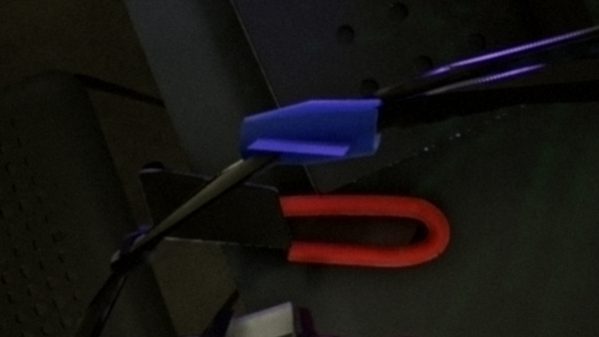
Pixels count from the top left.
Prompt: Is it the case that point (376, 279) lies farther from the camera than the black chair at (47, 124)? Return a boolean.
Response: false

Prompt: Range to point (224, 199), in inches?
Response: 7 inches

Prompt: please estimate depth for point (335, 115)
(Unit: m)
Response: 0.06 meters

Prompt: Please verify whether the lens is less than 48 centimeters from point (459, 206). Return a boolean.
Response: true

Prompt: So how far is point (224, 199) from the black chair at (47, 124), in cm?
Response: 43 centimeters

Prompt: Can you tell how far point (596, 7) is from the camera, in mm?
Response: 162 millimeters

